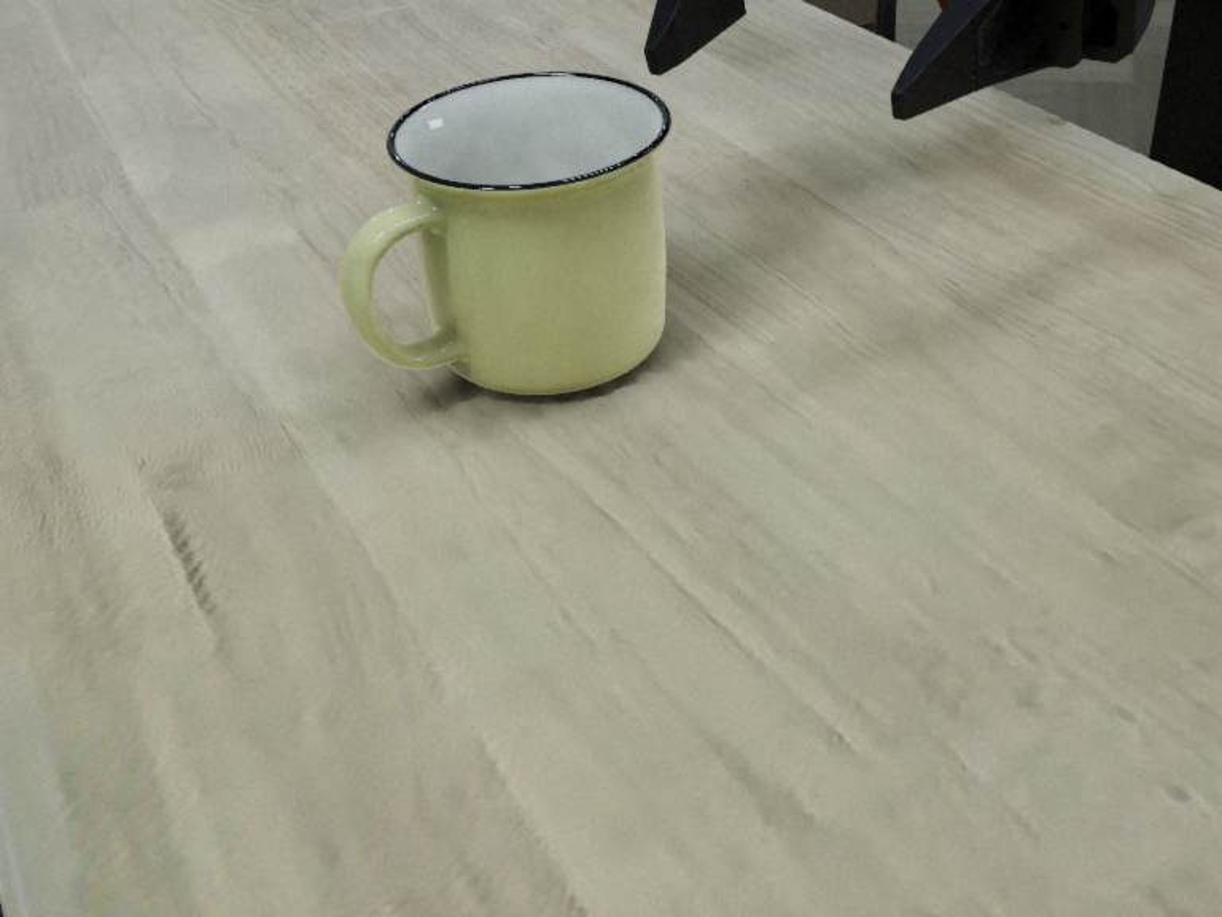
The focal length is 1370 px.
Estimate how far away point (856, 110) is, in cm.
66.5
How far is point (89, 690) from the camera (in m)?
0.385
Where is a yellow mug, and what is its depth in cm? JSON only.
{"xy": [567, 182], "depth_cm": 42.6}
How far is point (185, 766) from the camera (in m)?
0.360
